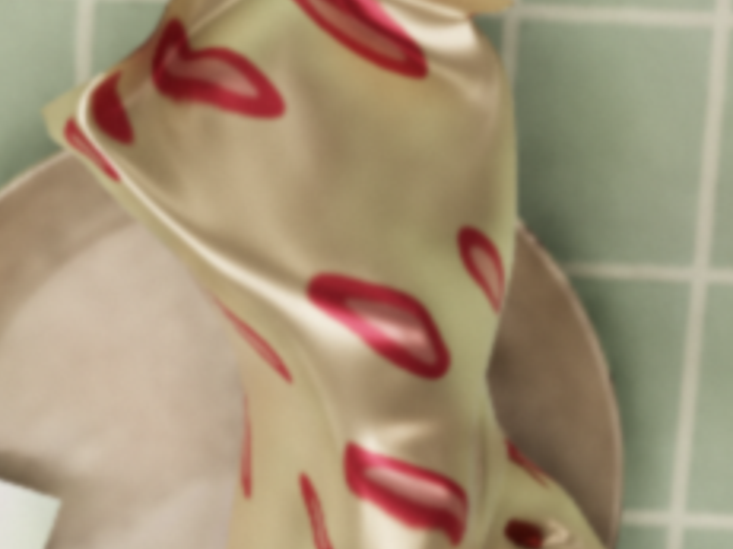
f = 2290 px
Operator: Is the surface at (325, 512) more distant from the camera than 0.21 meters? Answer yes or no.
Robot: Yes.
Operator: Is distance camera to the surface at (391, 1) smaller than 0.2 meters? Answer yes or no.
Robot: No.
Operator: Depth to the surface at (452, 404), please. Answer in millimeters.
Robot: 362
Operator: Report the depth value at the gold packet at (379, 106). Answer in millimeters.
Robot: 371
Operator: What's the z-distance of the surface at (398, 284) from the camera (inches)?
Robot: 13.9
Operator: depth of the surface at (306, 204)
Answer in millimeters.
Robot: 358
